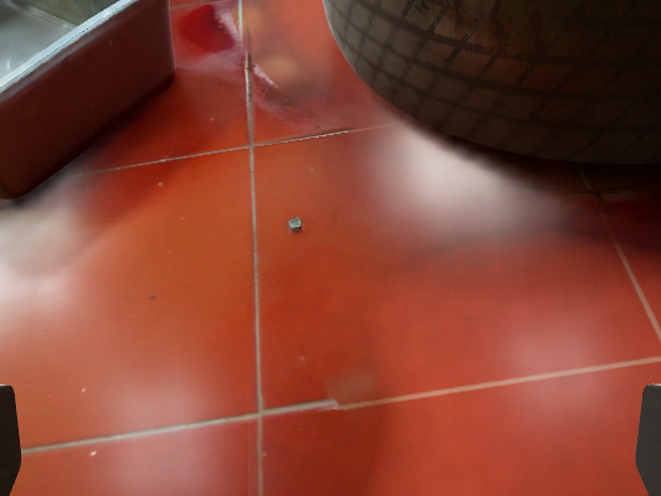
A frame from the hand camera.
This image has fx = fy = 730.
### Is the distance from the camera to pixel [550, 145] smaller than the distance from the camera to pixel [644, 479]? (yes/no)
No.

### In terms of distance from the camera, does pixel [486, 16] exceed pixel [10, 24]? (yes/no)
No.

### Where along the depth axis is pixel [84, 25], counting from the camera?
666 mm.

### Along the viewing direction, how far away is pixel [607, 13]?
512 mm.

